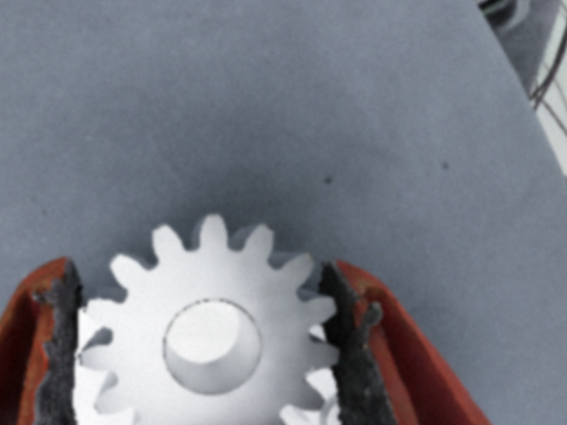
Operator: How far is the spot at pixel (51,111) from me, looking through this camera?
Robot: Around 15.3 centimeters.
Operator: Where along the depth axis is the spot at pixel (148,367), counting from the camera?
Robot: Estimated at 8.5 centimeters.
Operator: How far off is the silver gear located at (246,404) from the spot at pixel (398,291)?
Robot: The distance is about 9.1 centimeters.
Operator: Depth estimate for the spot at pixel (6,278), please.
Robot: The depth is 14.7 centimeters.
Operator: Who's farther from the camera here, the silver gear located at (246,404) or the spot at pixel (82,206)?
Robot: It's the spot at pixel (82,206).
Operator: The spot at pixel (300,338) — depth?
Robot: Roughly 9.0 centimeters from the viewpoint.
Operator: Give me the range from the camera to the spot at pixel (398,291).
Robot: It's 17.0 centimeters away.
